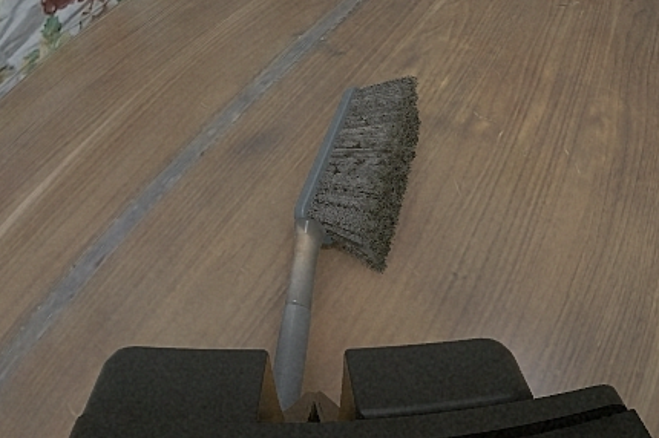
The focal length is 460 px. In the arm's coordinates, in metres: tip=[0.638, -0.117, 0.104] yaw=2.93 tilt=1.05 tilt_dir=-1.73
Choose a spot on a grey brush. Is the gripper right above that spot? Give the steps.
Grey brush: at (371, 144)
Where the gripper would land: (328, 425)
Gap right in the image ~ 0.036 m
Gap up in the image ~ 0.161 m
Image right, in the arm's axes = (cos(yaw), sin(yaw)) = (cos(2.93), sin(2.93)) = (-0.978, 0.210)
Image up, in the arm's axes = (-sin(yaw), cos(yaw)) = (-0.210, -0.978)
Move = gap right * image right + gap up * image up = 0.036 * (-0.978, 0.210) + 0.161 * (-0.210, -0.978) = (-0.069, -0.150) m
Goal = tip + move = (0.638, -0.117) + (-0.069, -0.150) = (0.569, -0.267) m
Length of the move = sqrt((-0.069)**2 + (-0.150)**2) = 0.165 m
Lined up (within 0.02 m)? 0.165 >= 0.02, so no
